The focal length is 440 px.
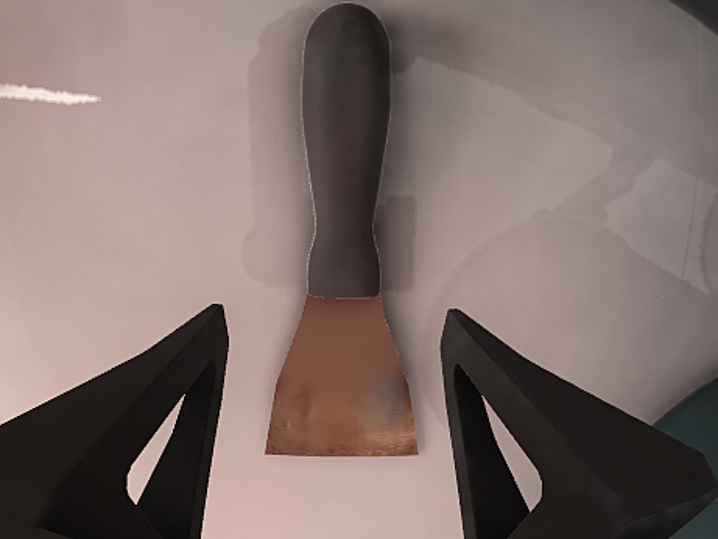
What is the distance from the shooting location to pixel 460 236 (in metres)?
0.176

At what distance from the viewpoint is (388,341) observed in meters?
0.182

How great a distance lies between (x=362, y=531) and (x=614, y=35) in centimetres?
28.6

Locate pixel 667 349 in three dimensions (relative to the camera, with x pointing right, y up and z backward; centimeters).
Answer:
(16.9, -4.8, -20.0)

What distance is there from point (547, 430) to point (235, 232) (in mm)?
143

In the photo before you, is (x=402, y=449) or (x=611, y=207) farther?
(x=402, y=449)

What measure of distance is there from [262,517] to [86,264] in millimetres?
165

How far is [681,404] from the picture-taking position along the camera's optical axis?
199mm

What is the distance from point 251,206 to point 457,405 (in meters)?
0.111

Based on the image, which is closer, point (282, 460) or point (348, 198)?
point (348, 198)

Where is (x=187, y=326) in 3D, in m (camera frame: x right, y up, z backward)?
(-0.038, -0.013, -0.092)

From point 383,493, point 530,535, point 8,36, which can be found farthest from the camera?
point 383,493

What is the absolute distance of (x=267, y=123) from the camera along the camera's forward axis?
0.160 meters

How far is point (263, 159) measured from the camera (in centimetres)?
16.4

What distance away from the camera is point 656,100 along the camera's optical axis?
0.530 feet

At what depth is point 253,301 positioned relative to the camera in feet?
0.594

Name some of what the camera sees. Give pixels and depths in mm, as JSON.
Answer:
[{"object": "scraper", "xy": [341, 98], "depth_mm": 138}]

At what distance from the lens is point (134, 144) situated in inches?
6.30
